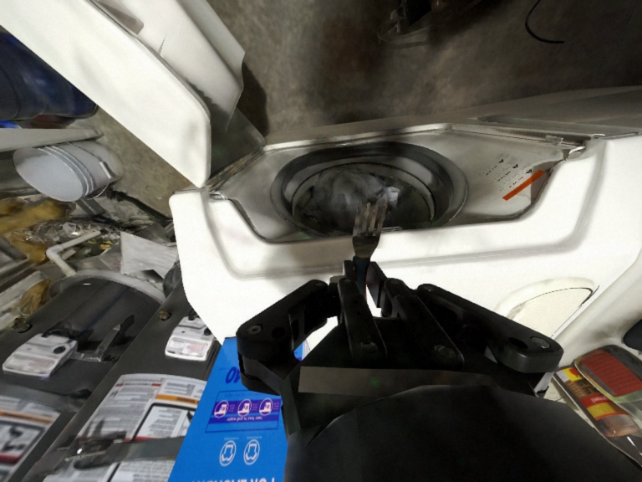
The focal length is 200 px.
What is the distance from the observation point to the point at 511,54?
0.824 m

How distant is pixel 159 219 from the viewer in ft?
4.144

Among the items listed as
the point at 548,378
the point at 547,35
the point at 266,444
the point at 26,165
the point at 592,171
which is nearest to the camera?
the point at 548,378

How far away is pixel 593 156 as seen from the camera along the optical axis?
27.1 cm

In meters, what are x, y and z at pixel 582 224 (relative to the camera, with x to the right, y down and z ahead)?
(0.368, -0.023, 0.276)

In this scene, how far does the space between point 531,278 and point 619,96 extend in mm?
702

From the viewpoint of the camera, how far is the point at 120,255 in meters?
0.890

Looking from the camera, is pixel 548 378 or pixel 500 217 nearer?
pixel 548 378

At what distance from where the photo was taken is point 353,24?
0.774m

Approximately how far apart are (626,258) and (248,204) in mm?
583

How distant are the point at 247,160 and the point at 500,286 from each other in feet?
1.843

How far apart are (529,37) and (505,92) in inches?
7.02

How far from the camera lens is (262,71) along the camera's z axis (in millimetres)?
854

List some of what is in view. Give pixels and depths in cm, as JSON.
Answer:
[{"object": "white bucket", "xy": [39, 166], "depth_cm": 90.3}]

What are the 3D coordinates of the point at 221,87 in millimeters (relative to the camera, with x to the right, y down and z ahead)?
(-167, -259, 331)

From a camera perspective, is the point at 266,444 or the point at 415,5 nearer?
the point at 266,444

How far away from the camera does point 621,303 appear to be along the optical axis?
1.096 ft

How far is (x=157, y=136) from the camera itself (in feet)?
0.780
